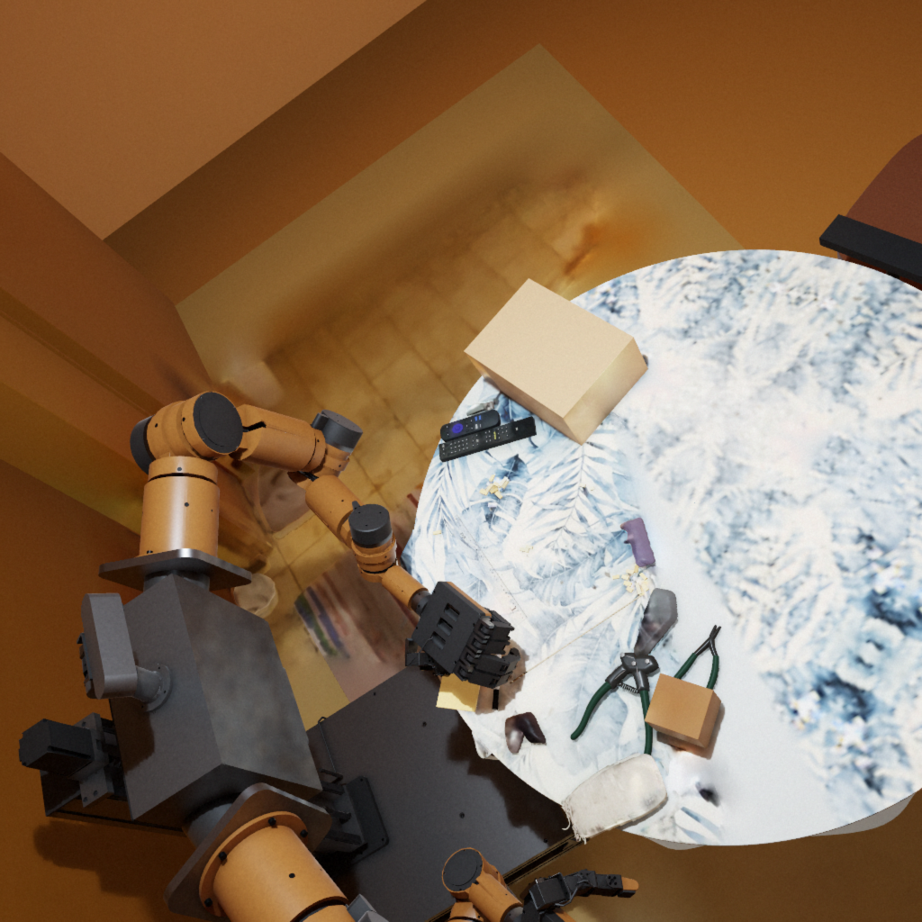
The physical width of the brown cardboard box located at (693, 710) comes out to 0.4ft.
A grasp on the off-white cloth located at (630, 776) requires a jaw opening of about 0.3ft.
Comparing the long black remote control located at (466, 447) with the off-white cloth located at (630, 776), the nearer to the camera is the off-white cloth.
The object referred to as the off-white cloth located at (630, 776) is roughly 0.6ft long.
Of the brown cardboard box located at (693, 710) and the short black remote control located at (487, 417), the one sitting further away is the short black remote control.
